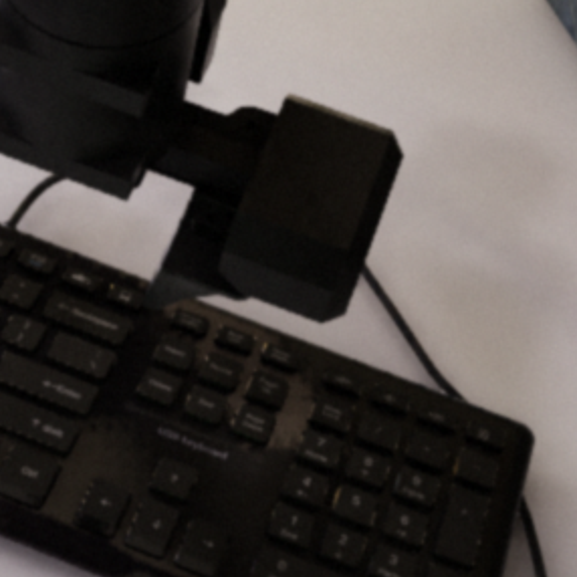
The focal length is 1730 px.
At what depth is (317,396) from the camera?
66.8 centimetres

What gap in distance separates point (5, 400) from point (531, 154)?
0.349m

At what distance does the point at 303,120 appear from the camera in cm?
51.1

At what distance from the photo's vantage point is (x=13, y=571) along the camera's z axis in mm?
598

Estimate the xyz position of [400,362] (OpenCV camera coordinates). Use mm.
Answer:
(46, 30, 733)

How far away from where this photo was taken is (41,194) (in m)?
0.752

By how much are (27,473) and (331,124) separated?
0.604 feet

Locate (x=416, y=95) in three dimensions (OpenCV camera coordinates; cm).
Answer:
(6.5, -9.8, 88.8)

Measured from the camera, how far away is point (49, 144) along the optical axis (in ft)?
1.583

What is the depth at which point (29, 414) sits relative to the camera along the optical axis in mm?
629

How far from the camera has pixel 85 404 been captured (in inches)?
25.12

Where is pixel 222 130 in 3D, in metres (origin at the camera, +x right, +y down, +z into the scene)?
(-0.020, -0.048, 0.520)

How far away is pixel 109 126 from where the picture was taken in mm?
473

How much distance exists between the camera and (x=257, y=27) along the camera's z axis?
0.899 metres
